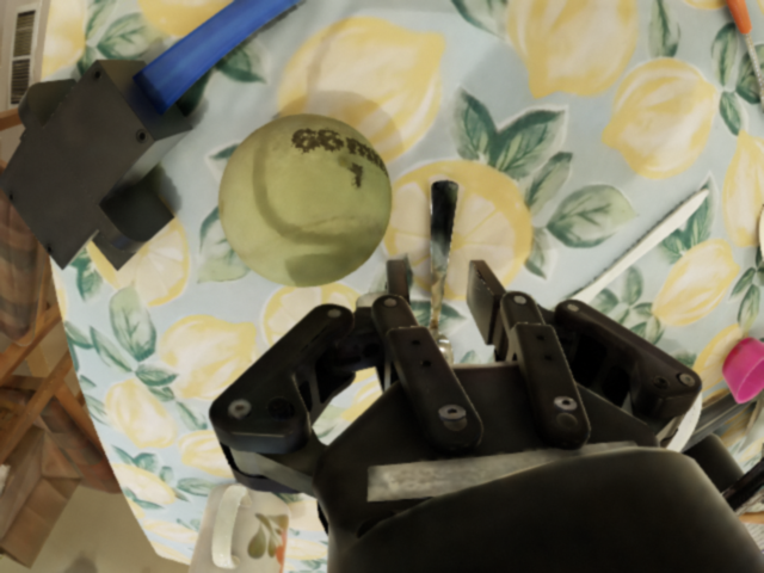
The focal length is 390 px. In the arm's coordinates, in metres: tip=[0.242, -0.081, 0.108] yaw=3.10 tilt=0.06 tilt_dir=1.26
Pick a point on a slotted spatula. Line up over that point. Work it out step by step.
Slotted spatula: pixel (755, 60)
Where the gripper would land: (427, 252)
Offset right in the picture ≈ 0.196 m
Offset up in the picture ≈ 0.138 m
Picture right, in the arm's axes = (cos(yaw), sin(yaw)) = (cos(3.10), sin(3.10)) = (-0.999, 0.042)
Picture up, in the arm's axes = (-sin(yaw), cos(yaw)) = (-0.042, -0.999)
Move = offset right * picture right + offset up * picture up = 0.196 * (-0.999, 0.042) + 0.138 * (-0.042, -0.999) = (-0.202, -0.130) m
Target = tip + move = (0.242, -0.081) + (-0.202, -0.130) = (0.040, -0.211) m
Length of the move = sqrt((-0.202)^2 + (-0.130)^2) = 0.240 m
Lined up already (within 0.02 m)? 0.240 >= 0.02, so no
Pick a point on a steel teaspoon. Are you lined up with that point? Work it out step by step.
Steel teaspoon: pixel (444, 226)
Where the gripper would land: (427, 252)
Offset right in the picture ≈ 0.006 m
Offset up in the picture ≈ 0.016 m
Picture right, in the arm's axes = (cos(yaw), sin(yaw)) = (cos(3.10), sin(3.10)) = (-0.999, 0.042)
Picture up, in the arm's axes = (-sin(yaw), cos(yaw)) = (-0.042, -0.999)
Move = offset right * picture right + offset up * picture up = 0.006 * (-0.999, 0.042) + 0.016 * (-0.042, -0.999) = (-0.007, -0.016) m
Target = tip + move = (0.242, -0.081) + (-0.007, -0.016) = (0.235, -0.097) m
Length of the move = sqrt((-0.007)^2 + (-0.016)^2) = 0.017 m
Lined up (within 0.02 m)? 0.017 < 0.02, so yes
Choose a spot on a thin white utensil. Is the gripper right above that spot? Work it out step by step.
Thin white utensil: pixel (648, 240)
Where the gripper would land: (427, 252)
Offset right in the picture ≈ 0.132 m
Offset up in the picture ≈ 0.012 m
Picture right, in the arm's axes = (cos(yaw), sin(yaw)) = (cos(3.10), sin(3.10)) = (-0.999, 0.042)
Picture up, in the arm's axes = (-sin(yaw), cos(yaw)) = (-0.042, -0.999)
Move = offset right * picture right + offset up * picture up = 0.132 * (-0.999, 0.042) + 0.012 * (-0.042, -0.999) = (-0.132, -0.006) m
Target = tip + move = (0.242, -0.081) + (-0.132, -0.006) = (0.110, -0.087) m
Length of the move = sqrt((-0.132)^2 + (-0.006)^2) = 0.132 m
Lined up (within 0.02 m)? 0.132 >= 0.02, so no
